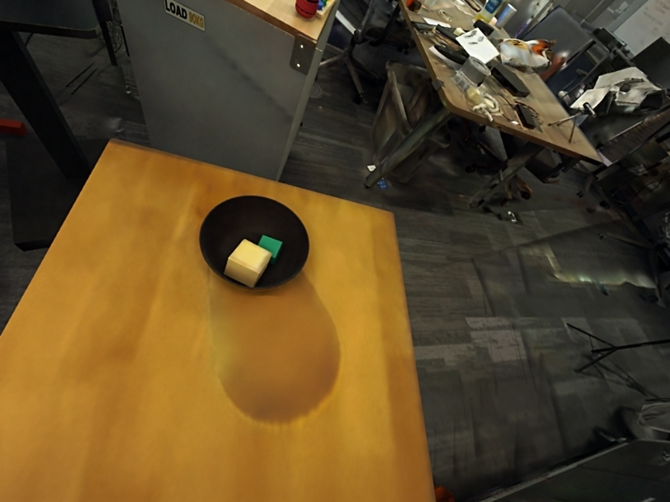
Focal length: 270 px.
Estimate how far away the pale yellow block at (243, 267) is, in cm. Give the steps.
Real span ~ 6.5 cm
Edge pixels: (237, 280), (256, 245)
Span in pixels = sqrt((256 - 237)**2 + (280 - 245)**2) = 40 px
Depth = focal length * real span / span in pixels = 270 * 6.5 / 40 = 43.9 cm
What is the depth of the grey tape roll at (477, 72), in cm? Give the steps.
Real span ~ 12.6 cm
Edge pixels: (464, 63), (485, 80)
Span in pixels = sqrt((485 - 464)**2 + (80 - 63)**2) = 27 px
Depth = focal length * real span / span in pixels = 270 * 12.6 / 27 = 126.0 cm
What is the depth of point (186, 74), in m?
0.738
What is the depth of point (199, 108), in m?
0.818
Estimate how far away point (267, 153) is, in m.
0.923
